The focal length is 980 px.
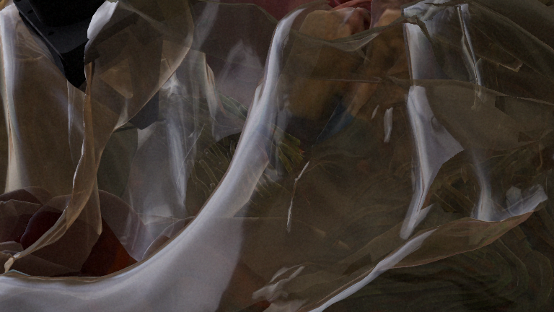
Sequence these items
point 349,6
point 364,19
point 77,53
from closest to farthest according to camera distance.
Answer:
point 77,53 → point 364,19 → point 349,6

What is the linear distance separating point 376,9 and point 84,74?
429 mm

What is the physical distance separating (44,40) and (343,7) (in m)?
0.48

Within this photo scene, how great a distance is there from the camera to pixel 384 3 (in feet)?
3.11

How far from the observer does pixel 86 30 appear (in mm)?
570

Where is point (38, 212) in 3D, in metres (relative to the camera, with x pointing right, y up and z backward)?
(-0.162, -0.038, -0.663)

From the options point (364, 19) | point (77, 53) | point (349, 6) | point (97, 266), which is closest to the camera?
point (77, 53)

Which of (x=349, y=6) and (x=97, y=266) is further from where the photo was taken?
(x=349, y=6)

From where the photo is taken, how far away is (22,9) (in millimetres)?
617

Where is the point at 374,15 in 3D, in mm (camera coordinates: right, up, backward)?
(96, 138, -961)

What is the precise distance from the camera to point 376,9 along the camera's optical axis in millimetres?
956

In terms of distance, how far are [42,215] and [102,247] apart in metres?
0.05

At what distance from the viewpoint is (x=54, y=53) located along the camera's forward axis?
60.3cm

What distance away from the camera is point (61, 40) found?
0.57 m

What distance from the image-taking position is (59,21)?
581 mm

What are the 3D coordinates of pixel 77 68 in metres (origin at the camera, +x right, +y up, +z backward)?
(-0.116, 0.050, -0.566)

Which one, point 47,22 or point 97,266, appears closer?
point 47,22

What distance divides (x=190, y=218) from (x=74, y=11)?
140 millimetres

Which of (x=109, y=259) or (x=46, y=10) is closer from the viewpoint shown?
(x=46, y=10)

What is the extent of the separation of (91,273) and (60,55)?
144 mm

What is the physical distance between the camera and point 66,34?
57.4 cm

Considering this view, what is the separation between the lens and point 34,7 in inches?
23.01
